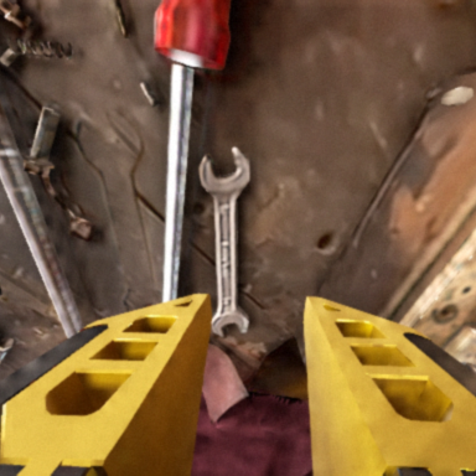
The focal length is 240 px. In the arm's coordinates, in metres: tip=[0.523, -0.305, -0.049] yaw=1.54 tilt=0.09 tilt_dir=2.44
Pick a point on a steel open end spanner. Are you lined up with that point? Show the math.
Steel open end spanner: pixel (233, 186)
Where the gripper would land: (256, 254)
Offset right in the picture ~ -0.010 m
Offset up in the picture ~ 0.037 m
Picture right, in the arm's axes = (cos(yaw), sin(yaw)) = (cos(1.54), sin(1.54)) = (0.031, 1.000)
Picture up, in the arm's axes = (-sin(yaw), cos(yaw)) = (-1.000, 0.031)
Move = offset right * picture right + offset up * picture up = -0.010 * (0.031, 1.000) + 0.037 * (-1.000, 0.031) = (-0.037, -0.009) m
Target = tip + move = (0.523, -0.305) + (-0.037, -0.009) = (0.486, -0.314) m
Distance to move = sqrt((-0.037)**2 + (-0.009)**2) = 0.038 m
Lined up (within 0.02 m)? 0.038 >= 0.02, so no
